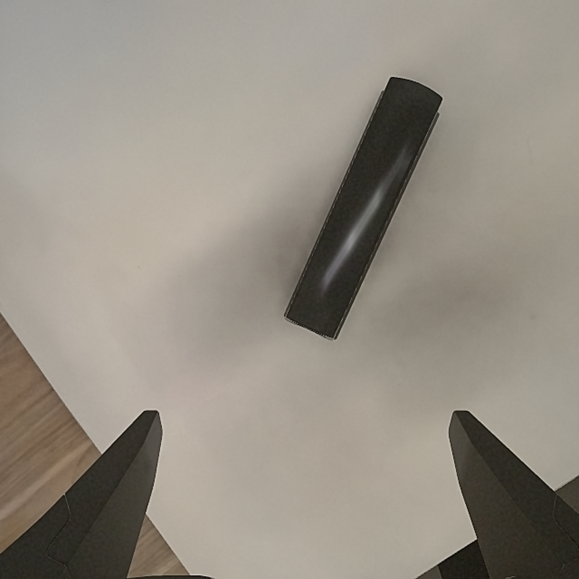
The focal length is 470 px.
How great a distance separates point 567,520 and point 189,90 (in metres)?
0.304

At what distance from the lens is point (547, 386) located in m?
0.296

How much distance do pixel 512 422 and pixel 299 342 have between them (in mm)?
144

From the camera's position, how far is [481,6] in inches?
11.37

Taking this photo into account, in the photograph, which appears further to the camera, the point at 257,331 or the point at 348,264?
the point at 257,331

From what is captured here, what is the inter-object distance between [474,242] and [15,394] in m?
0.341

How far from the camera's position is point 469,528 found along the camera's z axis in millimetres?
309

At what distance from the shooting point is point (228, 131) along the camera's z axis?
31.1 cm

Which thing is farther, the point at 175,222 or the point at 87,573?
the point at 175,222

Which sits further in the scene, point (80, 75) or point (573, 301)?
point (80, 75)

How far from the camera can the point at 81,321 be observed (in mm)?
328

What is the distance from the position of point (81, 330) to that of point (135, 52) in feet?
0.625

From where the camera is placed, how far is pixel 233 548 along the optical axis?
1.072 feet

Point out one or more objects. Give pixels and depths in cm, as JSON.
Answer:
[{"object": "black stapler", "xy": [341, 230], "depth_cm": 25.8}]

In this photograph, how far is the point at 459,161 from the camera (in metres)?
0.293

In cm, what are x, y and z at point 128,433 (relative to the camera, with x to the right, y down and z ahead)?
(-4.3, 3.9, 12.8)

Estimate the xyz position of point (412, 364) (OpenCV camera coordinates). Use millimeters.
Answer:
(79, 48, 304)

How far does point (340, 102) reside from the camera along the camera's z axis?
11.84 inches
